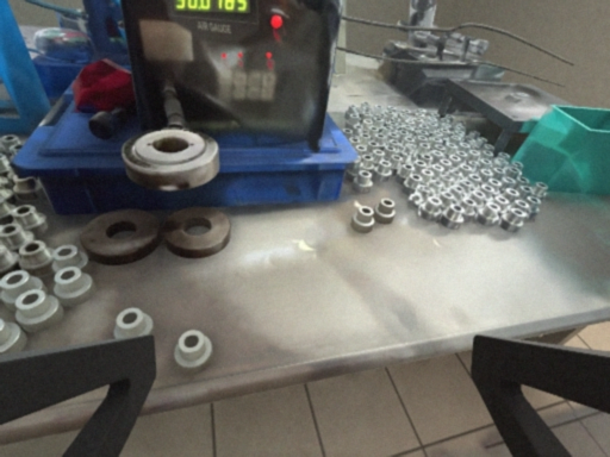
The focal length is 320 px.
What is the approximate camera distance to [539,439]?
0.249 feet

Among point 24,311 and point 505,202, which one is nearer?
point 24,311

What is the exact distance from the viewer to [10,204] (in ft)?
1.158

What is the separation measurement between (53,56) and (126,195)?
40.6cm

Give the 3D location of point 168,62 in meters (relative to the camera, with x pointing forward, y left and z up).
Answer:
(0.321, 0.137, 0.167)

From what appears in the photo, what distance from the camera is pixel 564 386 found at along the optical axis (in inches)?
2.60

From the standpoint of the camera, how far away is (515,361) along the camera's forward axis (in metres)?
0.080

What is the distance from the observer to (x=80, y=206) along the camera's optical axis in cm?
36.5

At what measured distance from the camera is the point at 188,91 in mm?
343

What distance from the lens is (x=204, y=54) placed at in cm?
32.1

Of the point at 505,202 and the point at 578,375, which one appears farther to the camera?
the point at 505,202

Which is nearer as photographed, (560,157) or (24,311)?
(24,311)

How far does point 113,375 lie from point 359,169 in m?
0.451

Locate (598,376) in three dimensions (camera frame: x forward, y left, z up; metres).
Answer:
(0.059, -0.054, -0.027)

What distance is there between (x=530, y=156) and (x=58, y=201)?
28.81 inches

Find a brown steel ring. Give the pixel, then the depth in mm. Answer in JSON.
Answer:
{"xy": [138, 246], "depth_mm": 328}

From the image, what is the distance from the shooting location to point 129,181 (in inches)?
14.18

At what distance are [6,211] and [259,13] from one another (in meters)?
0.333
